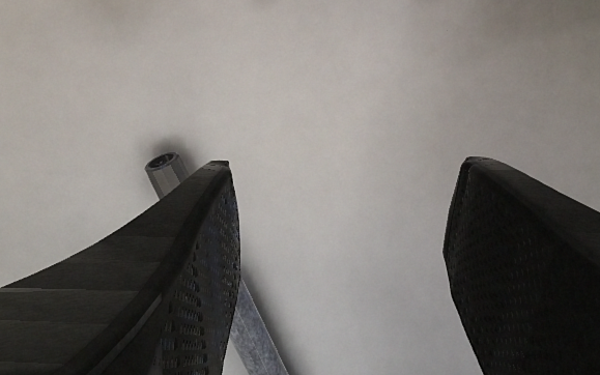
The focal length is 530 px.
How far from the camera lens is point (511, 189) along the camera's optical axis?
7.4 cm

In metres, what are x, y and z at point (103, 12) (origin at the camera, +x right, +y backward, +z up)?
(-0.059, -0.159, 0.052)

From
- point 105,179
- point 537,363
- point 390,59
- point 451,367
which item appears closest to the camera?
point 537,363

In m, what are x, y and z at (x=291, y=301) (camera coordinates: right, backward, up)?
(-0.003, -0.213, -0.046)

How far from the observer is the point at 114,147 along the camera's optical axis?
181 millimetres

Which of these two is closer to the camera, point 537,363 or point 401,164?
point 537,363

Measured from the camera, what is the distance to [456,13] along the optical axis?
156 millimetres

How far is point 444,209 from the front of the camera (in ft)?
0.623

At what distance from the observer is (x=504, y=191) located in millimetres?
74

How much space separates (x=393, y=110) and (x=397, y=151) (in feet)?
0.050

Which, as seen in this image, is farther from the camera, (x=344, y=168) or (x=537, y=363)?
(x=344, y=168)

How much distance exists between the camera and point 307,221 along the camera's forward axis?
194 millimetres

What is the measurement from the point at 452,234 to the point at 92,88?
0.127 meters

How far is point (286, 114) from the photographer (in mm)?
174

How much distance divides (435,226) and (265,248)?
0.208 ft

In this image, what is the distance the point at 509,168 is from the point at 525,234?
19 mm

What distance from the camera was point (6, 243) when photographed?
0.202 m

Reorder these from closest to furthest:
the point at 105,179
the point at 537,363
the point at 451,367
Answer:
the point at 537,363 → the point at 105,179 → the point at 451,367

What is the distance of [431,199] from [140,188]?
0.103 m

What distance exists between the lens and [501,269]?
75mm

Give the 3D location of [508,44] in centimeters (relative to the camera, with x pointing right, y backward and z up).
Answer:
(6.3, -16.0, 4.4)

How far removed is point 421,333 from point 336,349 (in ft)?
0.119

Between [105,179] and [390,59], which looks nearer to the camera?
[390,59]
